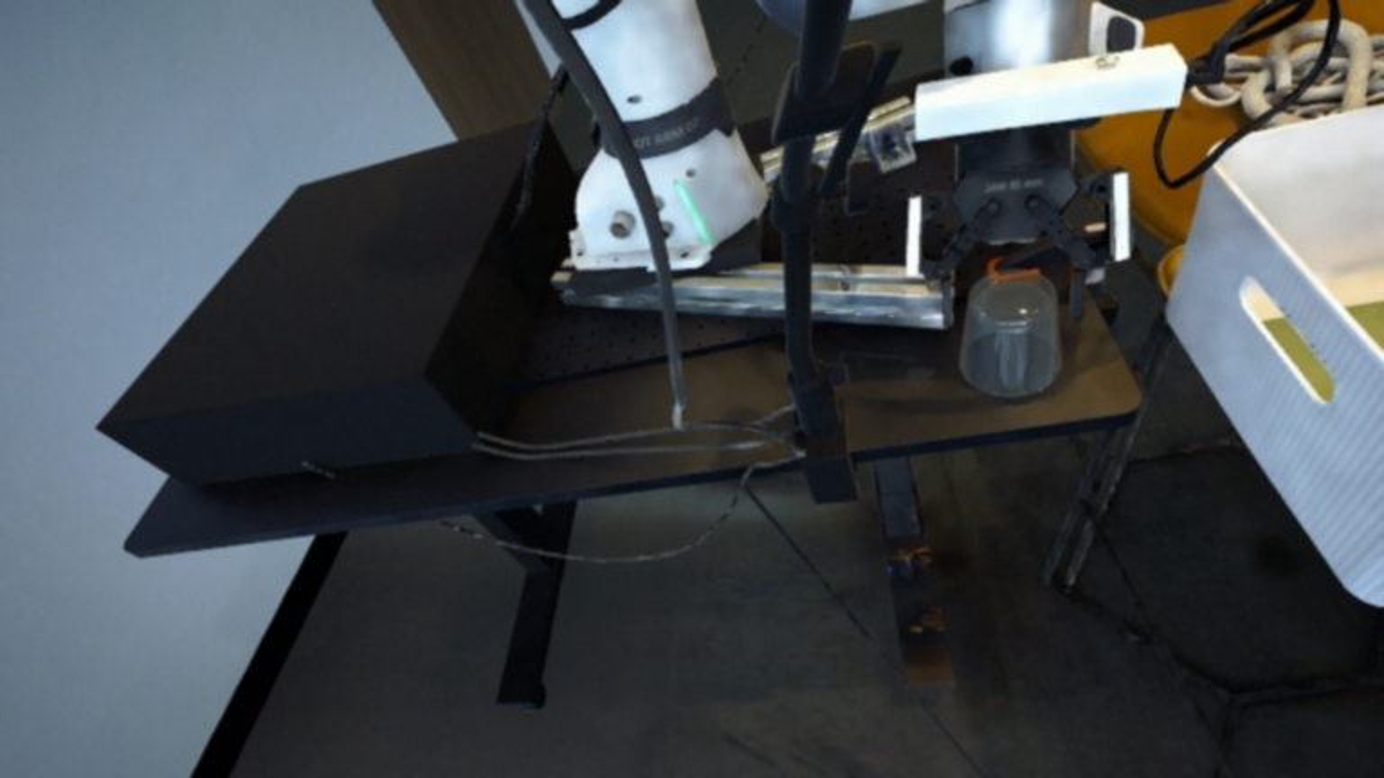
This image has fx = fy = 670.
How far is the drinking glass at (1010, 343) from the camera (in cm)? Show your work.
Actual span ≈ 10.1 cm
Opposite edges: (1010, 270), (1010, 398)
Apparent span = 398 - 270 = 128 px
Distance = focal length · actual span / apparent span = 670 · 10.1 / 128 = 52.9 cm
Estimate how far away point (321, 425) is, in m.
0.686
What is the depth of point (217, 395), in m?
0.697
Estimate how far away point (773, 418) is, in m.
0.580
